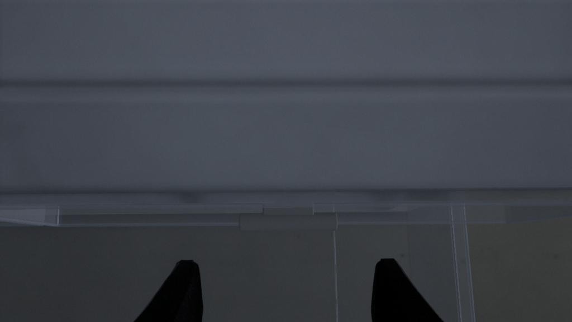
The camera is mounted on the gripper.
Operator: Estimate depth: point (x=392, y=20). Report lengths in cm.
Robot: 9.1
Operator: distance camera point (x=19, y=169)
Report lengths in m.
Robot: 0.081
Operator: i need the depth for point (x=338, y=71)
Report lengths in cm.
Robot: 8.9
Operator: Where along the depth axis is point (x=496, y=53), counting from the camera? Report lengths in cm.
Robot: 9.0
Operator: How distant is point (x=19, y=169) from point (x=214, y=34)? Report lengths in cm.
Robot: 4.4
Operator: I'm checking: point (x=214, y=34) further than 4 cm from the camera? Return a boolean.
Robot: True
